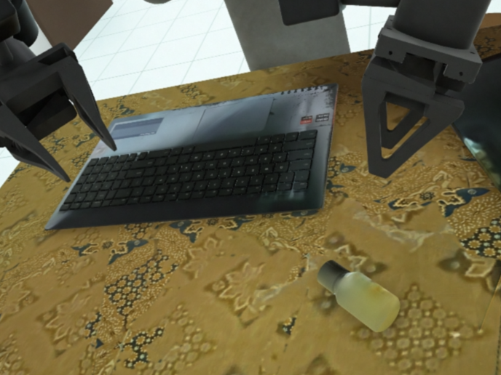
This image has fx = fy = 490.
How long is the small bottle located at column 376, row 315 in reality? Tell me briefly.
Approximately 0.055 meters.
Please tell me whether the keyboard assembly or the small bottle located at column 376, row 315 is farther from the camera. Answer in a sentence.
The keyboard assembly is further.
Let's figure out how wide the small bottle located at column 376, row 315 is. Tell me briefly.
Somewhere near 0.032 meters.
